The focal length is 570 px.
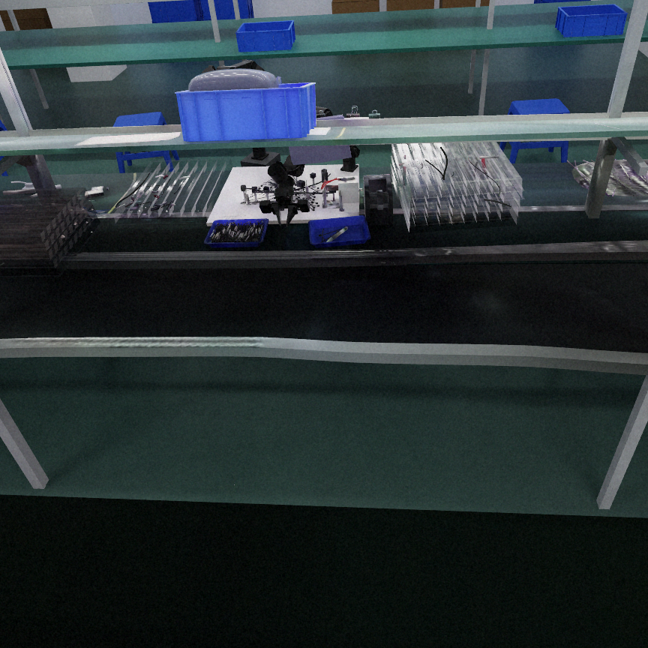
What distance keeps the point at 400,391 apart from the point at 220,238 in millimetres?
1036

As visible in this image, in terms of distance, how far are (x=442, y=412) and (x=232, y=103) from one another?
1486 millimetres

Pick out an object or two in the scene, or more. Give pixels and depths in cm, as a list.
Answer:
- large blue crate [230, 111]: 177.9 cm
- blue tray [358, 229]: 219.3 cm

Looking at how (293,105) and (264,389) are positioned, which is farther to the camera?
(264,389)

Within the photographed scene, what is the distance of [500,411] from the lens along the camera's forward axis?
7.945ft

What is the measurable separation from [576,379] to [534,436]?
1.331ft

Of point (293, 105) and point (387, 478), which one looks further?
point (387, 478)

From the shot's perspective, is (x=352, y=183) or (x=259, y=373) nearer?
(x=352, y=183)

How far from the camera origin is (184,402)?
259.7 cm

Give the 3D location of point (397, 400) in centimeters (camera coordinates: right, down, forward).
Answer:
(32.5, 33.8, 251.0)

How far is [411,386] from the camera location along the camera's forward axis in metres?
2.569

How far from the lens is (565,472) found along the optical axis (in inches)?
85.51

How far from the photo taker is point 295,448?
2354 millimetres

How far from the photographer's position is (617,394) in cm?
244.7

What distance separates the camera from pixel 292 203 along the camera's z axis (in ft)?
7.083

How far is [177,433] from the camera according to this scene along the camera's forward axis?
2.458m

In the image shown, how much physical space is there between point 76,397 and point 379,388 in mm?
1403

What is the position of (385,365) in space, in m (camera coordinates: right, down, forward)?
(0.288, 0.196, 2.684)
